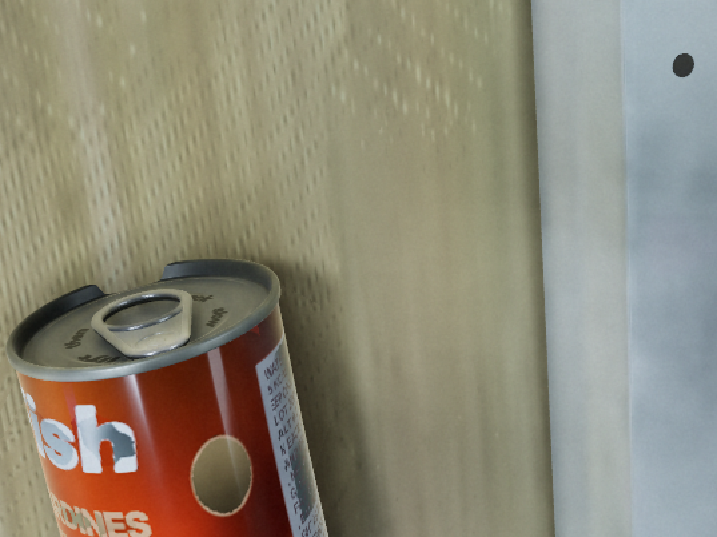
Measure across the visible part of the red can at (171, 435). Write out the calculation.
Real span ≈ 5.0 cm
Edge pixels: (40, 462), (300, 410)
Span in pixels = sqrt((300 - 40)^2 + (462 - 410)^2) = 265 px
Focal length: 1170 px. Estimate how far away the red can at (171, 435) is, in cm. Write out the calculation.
Depth = focal length * real span / span in pixels = 1170 * 5.0 / 265 = 22.1 cm
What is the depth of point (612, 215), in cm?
23.3
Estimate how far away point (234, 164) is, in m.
0.246
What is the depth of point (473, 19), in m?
0.250
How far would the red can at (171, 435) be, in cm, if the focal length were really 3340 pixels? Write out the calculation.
Depth = focal length * real span / span in pixels = 3340 * 5.0 / 265 = 63.0 cm
